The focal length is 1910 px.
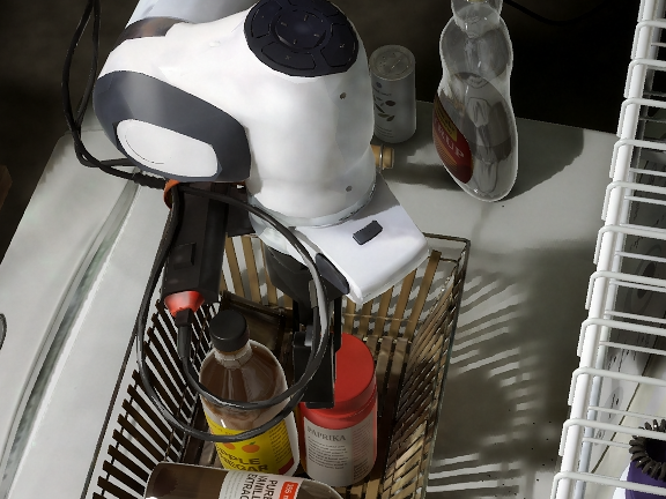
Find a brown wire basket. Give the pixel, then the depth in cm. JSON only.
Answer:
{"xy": [429, 321], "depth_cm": 159.8}

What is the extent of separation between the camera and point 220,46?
1.171 meters

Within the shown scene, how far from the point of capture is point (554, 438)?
156.5cm

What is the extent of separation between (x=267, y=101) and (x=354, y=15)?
78.81 inches

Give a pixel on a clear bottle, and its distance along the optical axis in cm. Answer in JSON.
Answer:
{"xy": [468, 155], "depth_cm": 167.4}

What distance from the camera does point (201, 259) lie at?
4.158 ft

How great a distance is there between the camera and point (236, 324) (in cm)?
140.5

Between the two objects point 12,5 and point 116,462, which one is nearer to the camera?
point 116,462

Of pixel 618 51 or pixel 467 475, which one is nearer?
pixel 467 475

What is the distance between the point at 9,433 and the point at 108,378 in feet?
0.311

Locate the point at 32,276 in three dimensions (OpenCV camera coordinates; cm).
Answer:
(-27.5, 2.5, 175.4)

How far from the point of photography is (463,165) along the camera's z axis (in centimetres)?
169.0

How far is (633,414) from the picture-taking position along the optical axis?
121.3 cm

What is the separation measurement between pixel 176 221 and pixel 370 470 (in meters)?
0.345

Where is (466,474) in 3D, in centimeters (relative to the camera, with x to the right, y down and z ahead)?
(10.9, 18.3, 154.8)

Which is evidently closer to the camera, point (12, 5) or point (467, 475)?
point (467, 475)

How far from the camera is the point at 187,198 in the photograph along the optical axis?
1307mm

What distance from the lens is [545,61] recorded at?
3061mm

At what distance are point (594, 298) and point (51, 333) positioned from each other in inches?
37.62
